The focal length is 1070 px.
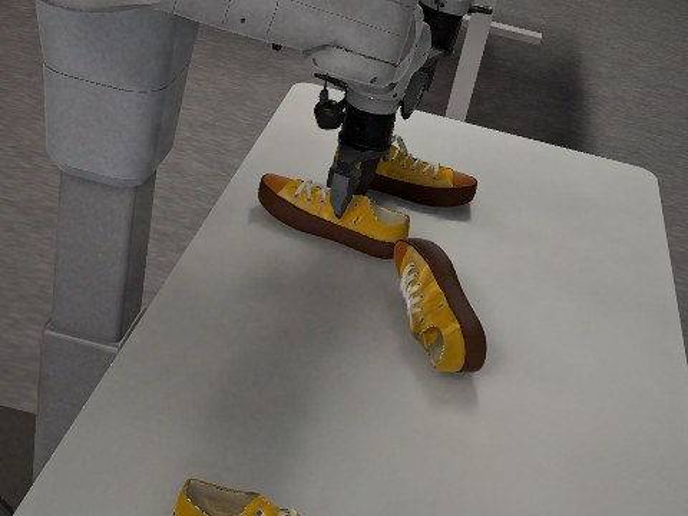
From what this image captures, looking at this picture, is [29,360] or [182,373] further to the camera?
[29,360]

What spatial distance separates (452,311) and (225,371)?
291mm

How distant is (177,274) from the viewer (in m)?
1.406

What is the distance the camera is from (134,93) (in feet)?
4.027

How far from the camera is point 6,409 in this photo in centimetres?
213.7

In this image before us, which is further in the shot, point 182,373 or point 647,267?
point 647,267

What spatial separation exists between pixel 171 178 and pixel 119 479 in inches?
86.01

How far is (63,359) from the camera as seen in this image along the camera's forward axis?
1.467m

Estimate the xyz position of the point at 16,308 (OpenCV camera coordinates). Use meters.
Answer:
(-0.766, 0.119, 2.521)

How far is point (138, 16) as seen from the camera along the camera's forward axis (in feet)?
3.798

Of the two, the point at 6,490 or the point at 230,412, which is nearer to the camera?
the point at 230,412

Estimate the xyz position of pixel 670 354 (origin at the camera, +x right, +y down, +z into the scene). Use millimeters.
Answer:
(449, 133, 1464)

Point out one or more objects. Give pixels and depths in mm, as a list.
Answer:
- sneaker (308, 209): 1546 mm

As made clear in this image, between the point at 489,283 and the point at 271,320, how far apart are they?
0.353m

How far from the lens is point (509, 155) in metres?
1.932

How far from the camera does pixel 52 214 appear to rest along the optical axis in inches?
114.20

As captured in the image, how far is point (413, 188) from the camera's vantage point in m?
1.690

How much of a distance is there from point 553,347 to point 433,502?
14.76 inches
